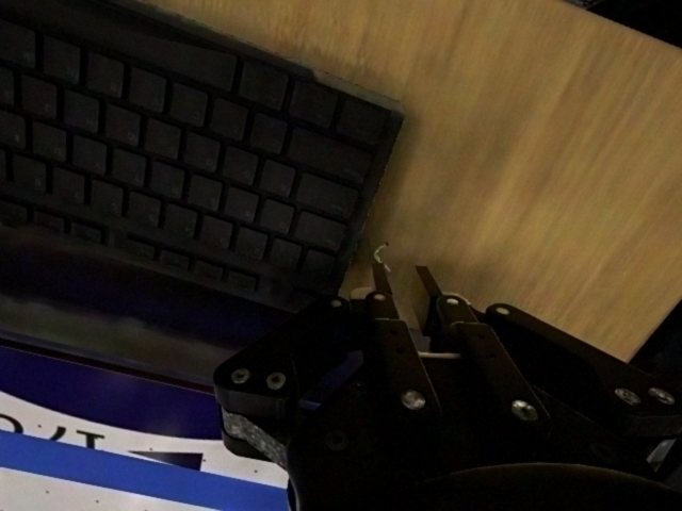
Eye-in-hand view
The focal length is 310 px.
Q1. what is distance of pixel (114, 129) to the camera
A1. 14.6 cm

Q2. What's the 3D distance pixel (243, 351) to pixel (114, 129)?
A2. 13.0 cm

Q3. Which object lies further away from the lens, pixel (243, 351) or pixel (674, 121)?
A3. pixel (674, 121)

